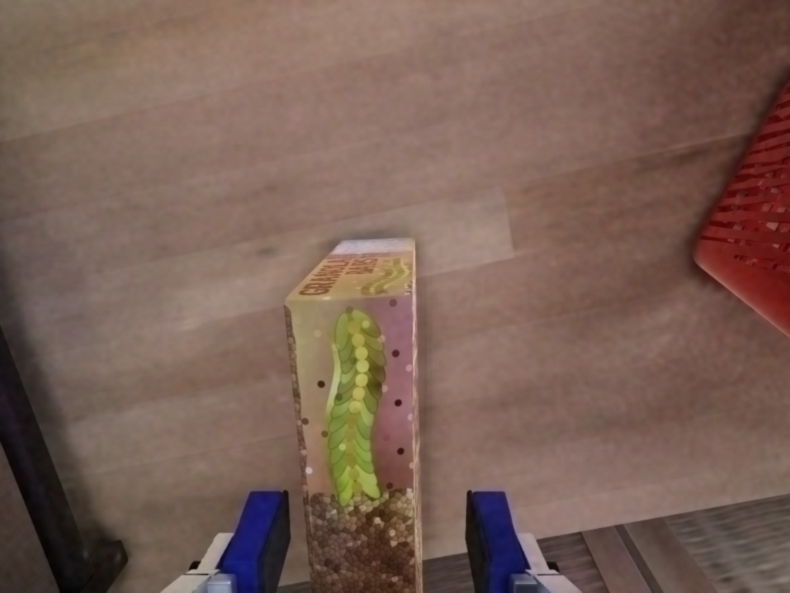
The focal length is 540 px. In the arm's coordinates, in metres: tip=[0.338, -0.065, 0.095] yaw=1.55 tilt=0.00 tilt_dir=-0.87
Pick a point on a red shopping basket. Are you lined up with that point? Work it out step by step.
Red shopping basket: at (760, 296)
Going straight down, the gripper lands at: (384, 385)
Error right in the picture ≈ 0.130 m
Error up in the picture ≈ 0.067 m
Picture right, in the arm's axes = (cos(yaw), sin(yaw)) = (cos(1.55), sin(1.55)) = (0.021, 1.000)
Picture up, in the arm's axes = (-sin(yaw), cos(yaw)) = (-1.000, 0.021)
Move = error right × picture right + error up × picture up = 0.130 × (0.021, 1.000) + 0.067 × (-1.000, 0.021) = (-0.064, 0.131) m
New position = tip + move = (0.338, -0.065) + (-0.064, 0.131) = (0.274, 0.066) m
Length of the move = √((-0.064)² + 0.131²) = 0.146 m
Lined up (within 0.02 m)? 0.146 ≥ 0.02, so no
